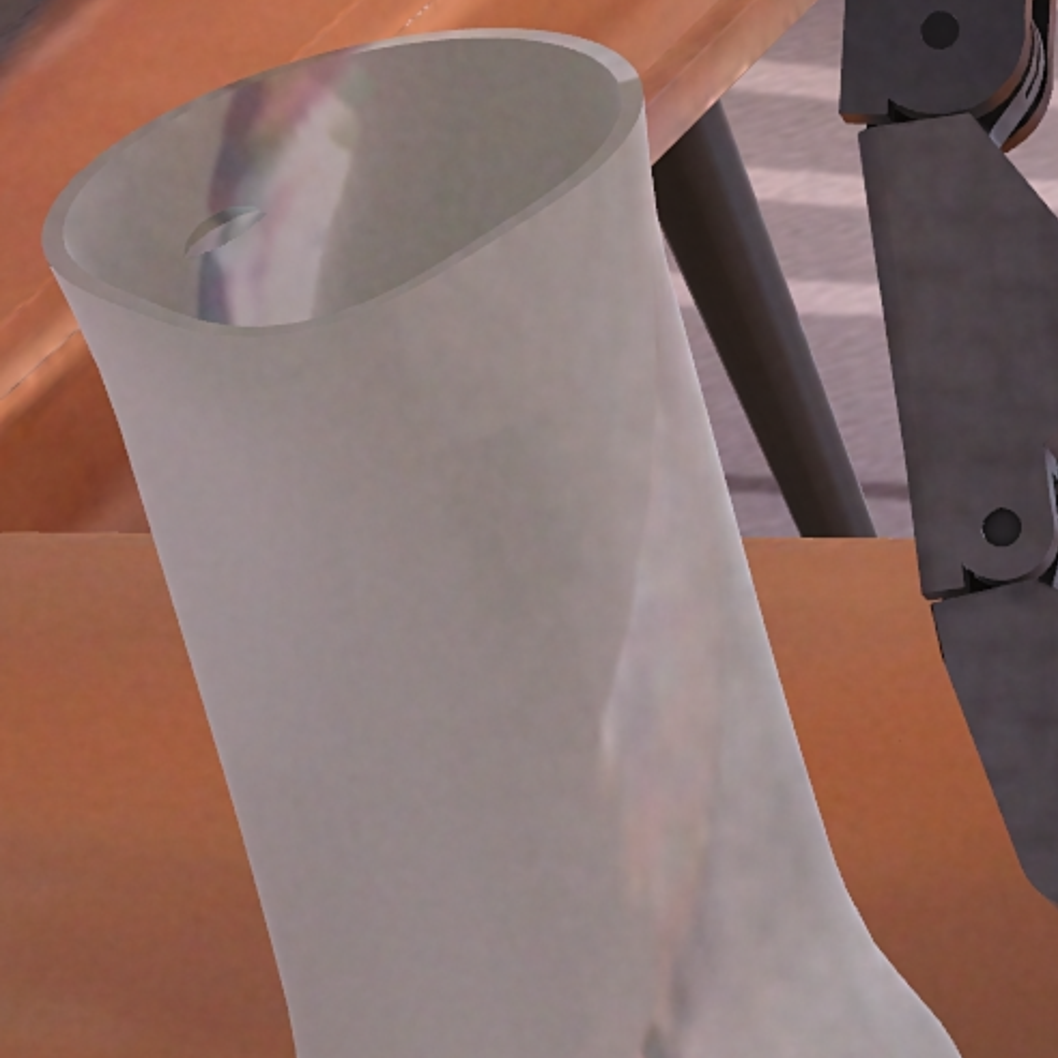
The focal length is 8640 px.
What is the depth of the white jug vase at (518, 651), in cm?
118.6
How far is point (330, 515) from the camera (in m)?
1.150
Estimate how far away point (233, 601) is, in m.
1.167
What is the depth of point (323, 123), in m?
1.209
